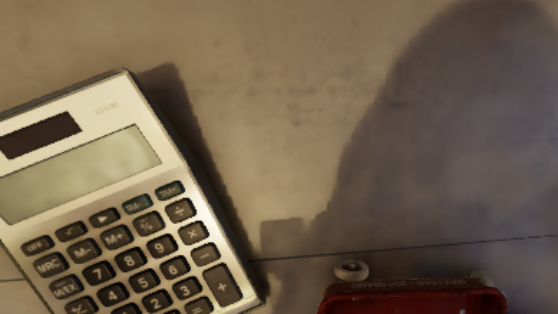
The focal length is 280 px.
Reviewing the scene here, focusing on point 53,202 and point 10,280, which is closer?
point 53,202

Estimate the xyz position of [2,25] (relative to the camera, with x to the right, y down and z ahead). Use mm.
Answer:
(-135, -67, 189)

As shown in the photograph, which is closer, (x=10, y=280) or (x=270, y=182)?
(x=270, y=182)

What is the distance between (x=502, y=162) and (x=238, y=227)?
0.176m

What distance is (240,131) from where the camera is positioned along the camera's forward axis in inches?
6.88

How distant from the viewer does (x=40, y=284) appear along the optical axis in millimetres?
178

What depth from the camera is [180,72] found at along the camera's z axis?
0.178m

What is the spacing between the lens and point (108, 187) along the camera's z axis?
0.549 ft

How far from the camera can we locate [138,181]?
166 mm

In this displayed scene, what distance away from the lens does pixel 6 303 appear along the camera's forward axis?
199mm

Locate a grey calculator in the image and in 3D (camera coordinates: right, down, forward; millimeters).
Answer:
[151,224], at (-62, 37, 166)

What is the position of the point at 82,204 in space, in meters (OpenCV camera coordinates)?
(-0.094, 0.026, 0.171)

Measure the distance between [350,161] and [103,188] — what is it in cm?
13.2

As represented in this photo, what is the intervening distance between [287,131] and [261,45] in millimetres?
51

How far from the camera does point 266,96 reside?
0.171 meters

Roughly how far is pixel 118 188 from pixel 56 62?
0.077 m

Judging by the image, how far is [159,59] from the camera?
17.9 cm
